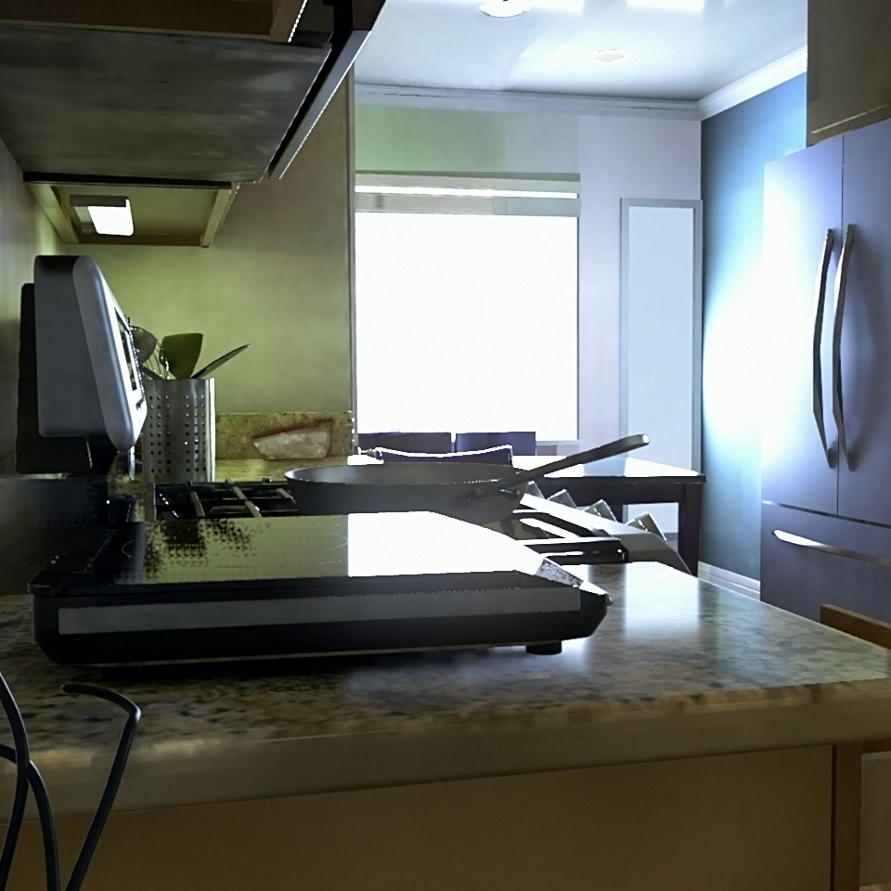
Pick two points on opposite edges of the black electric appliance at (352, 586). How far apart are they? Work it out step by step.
True size ≈ 33.8 cm
Edges: (31, 604), (576, 575)
Size in the image = √((576 − 31)² + (604 − 575)²) = 546 px
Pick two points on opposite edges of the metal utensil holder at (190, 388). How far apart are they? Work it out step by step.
True size ≈ 11.8 cm
Edges: (142, 433), (214, 432)
Size in the image = √((214 − 142)² + (433 − 432)²) = 72 px
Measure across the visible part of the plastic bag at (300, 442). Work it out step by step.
True size ≈ 16.4 cm
Edges: (259, 451), (329, 436)
Size in the image = √((329 − 259)² + (451 − 436)²) = 72 px
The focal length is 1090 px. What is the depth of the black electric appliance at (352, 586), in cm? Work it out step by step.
Depth = focal length × true size ÷ size in the image = 1090 × 33.8 ÷ 546 = 67.5 cm
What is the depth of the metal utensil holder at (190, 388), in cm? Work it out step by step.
Depth = focal length × true size ÷ size in the image = 1090 × 11.8 ÷ 72 = 178.6 cm
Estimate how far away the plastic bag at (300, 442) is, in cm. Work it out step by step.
Depth = focal length × true size ÷ size in the image = 1090 × 16.4 ÷ 72 = 248.3 cm
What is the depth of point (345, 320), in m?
2.520
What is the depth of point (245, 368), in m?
2.475
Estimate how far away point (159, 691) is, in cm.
63.2
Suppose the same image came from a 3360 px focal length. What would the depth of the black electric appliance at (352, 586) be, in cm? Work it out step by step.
Depth = focal length × true size ÷ size in the image = 3360 × 33.8 ÷ 546 = 208.0 cm
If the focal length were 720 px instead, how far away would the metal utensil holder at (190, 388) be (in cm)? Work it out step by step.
Depth = focal length × true size ÷ size in the image = 720 × 11.8 ÷ 72 = 118.0 cm
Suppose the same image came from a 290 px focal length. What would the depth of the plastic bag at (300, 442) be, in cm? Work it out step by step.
Depth = focal length × true size ÷ size in the image = 290 × 16.4 ÷ 72 = 66.1 cm
